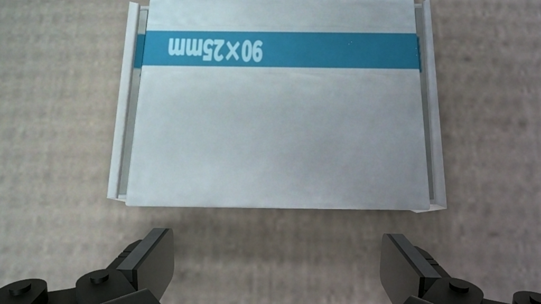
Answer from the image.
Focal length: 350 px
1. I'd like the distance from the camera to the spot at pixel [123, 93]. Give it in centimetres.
14.9
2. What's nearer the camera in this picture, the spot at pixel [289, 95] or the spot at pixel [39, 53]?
spot at pixel [289, 95]
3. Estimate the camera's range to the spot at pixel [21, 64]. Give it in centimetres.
18.9
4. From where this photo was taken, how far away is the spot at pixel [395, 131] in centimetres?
14.4
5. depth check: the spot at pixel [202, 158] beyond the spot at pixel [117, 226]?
No
